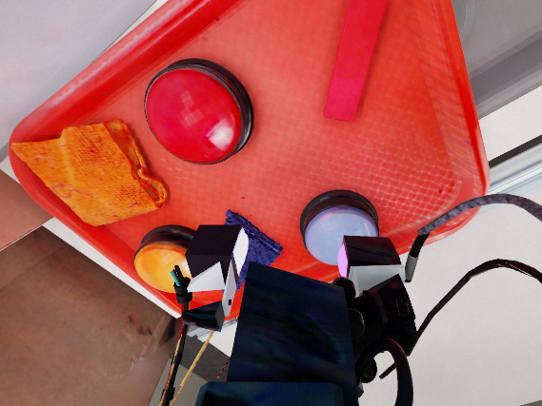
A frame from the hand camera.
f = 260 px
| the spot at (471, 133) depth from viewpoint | 18.5 cm. |
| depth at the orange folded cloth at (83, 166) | 24.5 cm. |
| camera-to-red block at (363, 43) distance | 16.8 cm. |
